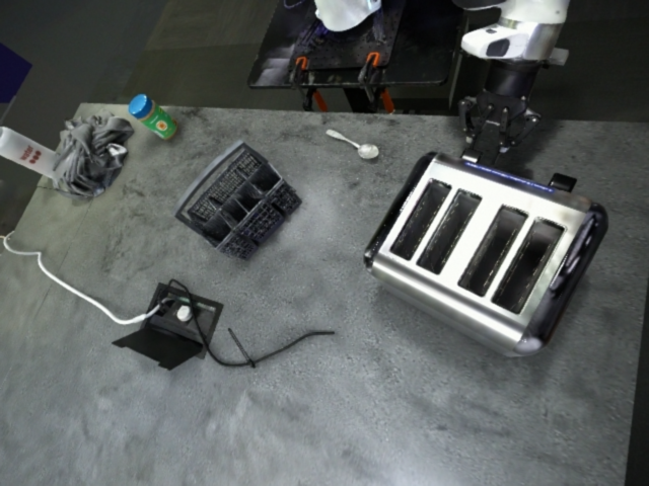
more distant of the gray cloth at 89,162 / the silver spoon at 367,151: the gray cloth
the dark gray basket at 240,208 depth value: 0.822 m
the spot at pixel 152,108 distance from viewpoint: 1.017 m
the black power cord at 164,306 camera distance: 0.904 m
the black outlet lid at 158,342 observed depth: 0.837 m
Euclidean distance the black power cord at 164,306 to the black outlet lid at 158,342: 0.103 m
